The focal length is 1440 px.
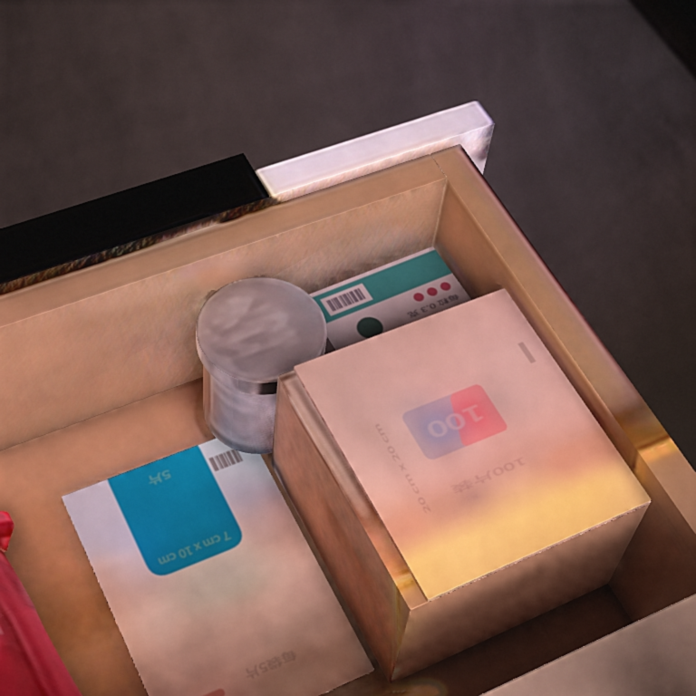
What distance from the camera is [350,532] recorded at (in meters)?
0.643

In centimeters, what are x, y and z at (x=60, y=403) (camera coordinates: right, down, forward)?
(-14.4, 2.8, 71.6)

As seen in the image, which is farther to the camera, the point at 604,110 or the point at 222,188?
the point at 604,110

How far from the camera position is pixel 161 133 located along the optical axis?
193.8cm

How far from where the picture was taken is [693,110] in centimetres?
204.8

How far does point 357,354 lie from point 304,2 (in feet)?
5.014

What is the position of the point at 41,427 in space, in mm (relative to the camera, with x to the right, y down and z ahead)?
(-155, 40, 725)

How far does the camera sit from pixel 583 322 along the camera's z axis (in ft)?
2.216

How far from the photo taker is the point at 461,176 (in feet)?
2.369

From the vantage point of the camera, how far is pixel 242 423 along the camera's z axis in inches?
27.91

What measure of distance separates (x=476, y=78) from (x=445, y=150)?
4.442ft

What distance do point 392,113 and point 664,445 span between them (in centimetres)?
140.7

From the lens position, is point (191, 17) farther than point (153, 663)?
Yes

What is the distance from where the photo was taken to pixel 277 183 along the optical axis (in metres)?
0.700

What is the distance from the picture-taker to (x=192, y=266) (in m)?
0.679

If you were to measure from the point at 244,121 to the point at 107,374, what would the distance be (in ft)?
4.226
